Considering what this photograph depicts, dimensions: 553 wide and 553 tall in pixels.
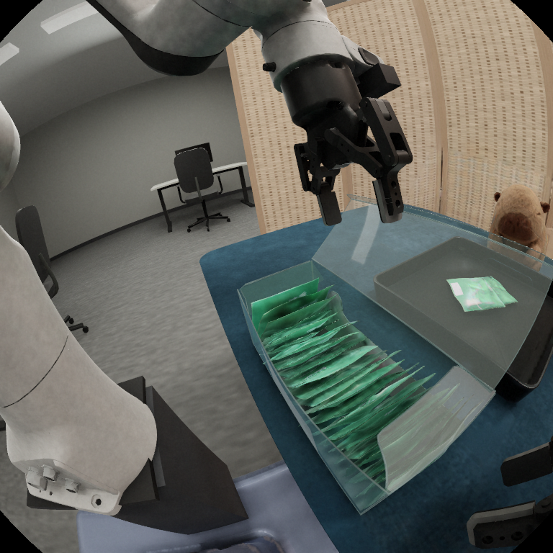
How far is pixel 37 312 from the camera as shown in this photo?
11.9 centimetres

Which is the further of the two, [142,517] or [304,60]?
[142,517]

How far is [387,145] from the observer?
0.15 meters

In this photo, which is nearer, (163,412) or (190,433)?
(163,412)

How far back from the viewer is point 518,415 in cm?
14.1

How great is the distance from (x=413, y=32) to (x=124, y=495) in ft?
4.94

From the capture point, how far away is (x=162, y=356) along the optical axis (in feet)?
4.35

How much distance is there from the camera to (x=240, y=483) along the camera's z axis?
1.329 feet

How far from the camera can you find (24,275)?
0.11 meters

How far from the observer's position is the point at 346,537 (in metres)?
0.11

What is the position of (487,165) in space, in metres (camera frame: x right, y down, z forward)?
(0.827, -0.437, 0.663)

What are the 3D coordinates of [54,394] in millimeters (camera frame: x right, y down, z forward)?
(-164, 87, 117)

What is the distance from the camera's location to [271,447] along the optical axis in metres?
0.81

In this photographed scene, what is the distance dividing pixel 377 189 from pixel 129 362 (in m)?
1.60

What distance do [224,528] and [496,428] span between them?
506mm

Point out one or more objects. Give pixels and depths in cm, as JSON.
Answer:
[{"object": "green tea sachet", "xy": [326, 335], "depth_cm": 23.0}]

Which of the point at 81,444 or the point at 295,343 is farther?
the point at 295,343

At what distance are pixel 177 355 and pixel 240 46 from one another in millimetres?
1680
